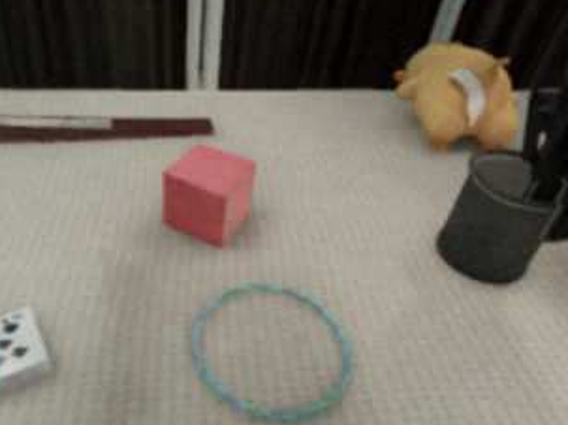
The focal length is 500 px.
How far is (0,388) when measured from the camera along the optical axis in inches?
13.09

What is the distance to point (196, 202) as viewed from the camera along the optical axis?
1.552ft

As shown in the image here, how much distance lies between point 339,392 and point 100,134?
0.426m

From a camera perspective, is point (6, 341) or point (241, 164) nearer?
point (6, 341)

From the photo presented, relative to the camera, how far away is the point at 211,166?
489 mm

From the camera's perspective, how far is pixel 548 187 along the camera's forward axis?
18.32 inches

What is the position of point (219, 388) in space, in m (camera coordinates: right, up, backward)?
(-0.053, -0.133, -0.372)

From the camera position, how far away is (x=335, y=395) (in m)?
0.388

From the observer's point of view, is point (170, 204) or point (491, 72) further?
point (491, 72)

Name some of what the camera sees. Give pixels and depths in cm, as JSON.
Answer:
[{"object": "folded fan", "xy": [32, 130], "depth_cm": 58.1}, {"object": "yellow plush toy", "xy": [471, 85], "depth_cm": 66.5}, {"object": "pink cube block", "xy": [219, 196], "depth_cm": 45.8}]

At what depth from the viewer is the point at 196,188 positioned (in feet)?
1.522

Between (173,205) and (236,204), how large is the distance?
6.2 cm

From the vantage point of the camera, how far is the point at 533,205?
46.1 cm

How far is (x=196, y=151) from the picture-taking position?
506mm

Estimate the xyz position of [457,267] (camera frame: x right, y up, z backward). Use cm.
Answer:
(15.9, -5.5, -52.6)

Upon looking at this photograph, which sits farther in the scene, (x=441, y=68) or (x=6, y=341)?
(x=441, y=68)

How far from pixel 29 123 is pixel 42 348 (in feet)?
1.134

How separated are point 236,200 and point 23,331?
0.737 ft
